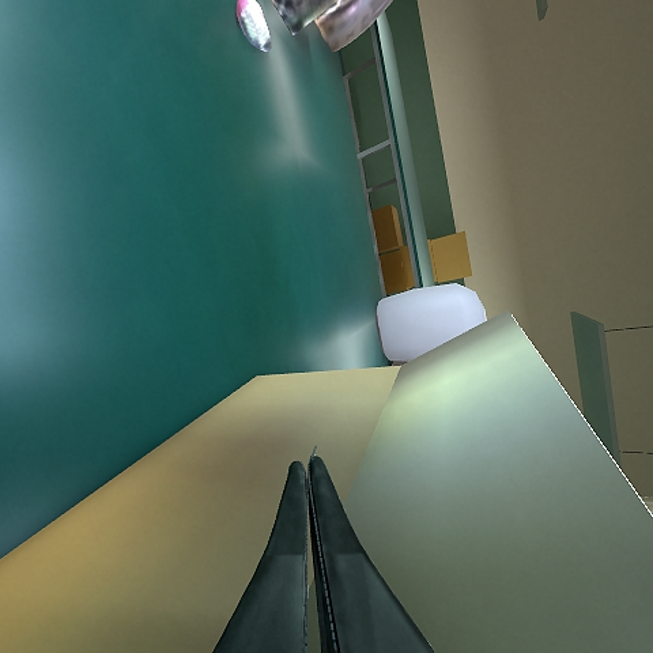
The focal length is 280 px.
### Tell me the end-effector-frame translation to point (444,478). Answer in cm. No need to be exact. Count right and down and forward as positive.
[+6, +3, +2]

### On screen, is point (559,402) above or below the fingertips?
above

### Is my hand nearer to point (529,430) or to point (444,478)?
point (444,478)

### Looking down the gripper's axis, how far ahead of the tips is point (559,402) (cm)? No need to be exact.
3

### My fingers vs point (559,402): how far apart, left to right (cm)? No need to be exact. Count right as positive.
+11

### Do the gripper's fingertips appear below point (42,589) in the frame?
no

